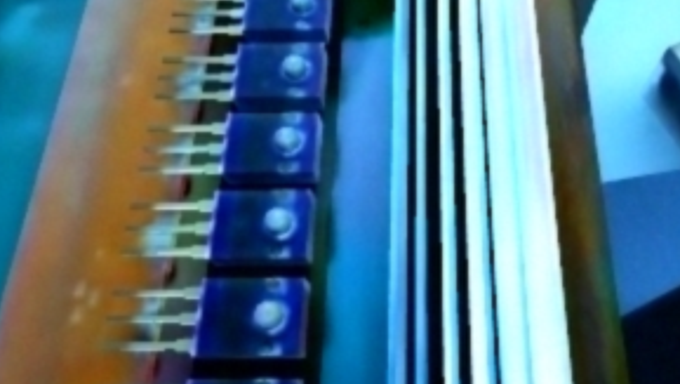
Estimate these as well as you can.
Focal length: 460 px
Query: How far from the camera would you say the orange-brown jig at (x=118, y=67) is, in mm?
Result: Approximately 139 mm.
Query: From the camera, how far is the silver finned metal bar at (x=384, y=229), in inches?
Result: Approximately 4.1 in.
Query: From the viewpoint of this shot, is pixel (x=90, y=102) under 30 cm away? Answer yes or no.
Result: Yes.
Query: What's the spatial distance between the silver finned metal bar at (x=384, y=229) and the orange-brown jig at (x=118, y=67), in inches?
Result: Approximately 3.3 in.
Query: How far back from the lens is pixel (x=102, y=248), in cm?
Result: Approximately 11.5 cm.
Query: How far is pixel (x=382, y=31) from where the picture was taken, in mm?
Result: Approximately 130 mm.
